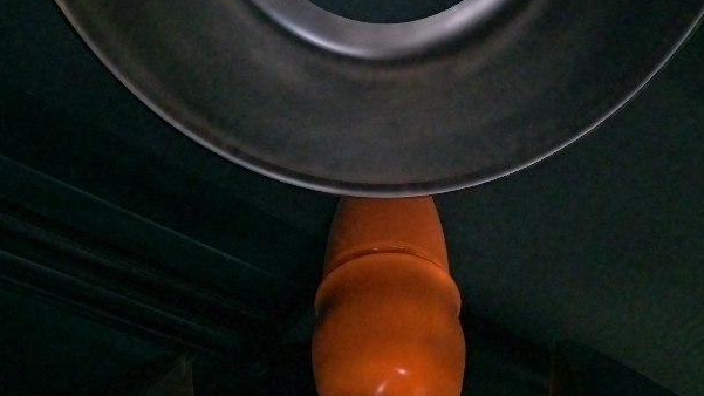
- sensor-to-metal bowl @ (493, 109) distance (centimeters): 12
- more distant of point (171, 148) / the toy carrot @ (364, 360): point (171, 148)
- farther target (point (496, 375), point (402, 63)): point (496, 375)
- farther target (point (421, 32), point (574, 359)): point (421, 32)
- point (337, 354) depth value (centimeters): 12
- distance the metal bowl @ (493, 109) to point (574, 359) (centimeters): 6
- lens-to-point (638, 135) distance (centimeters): 15
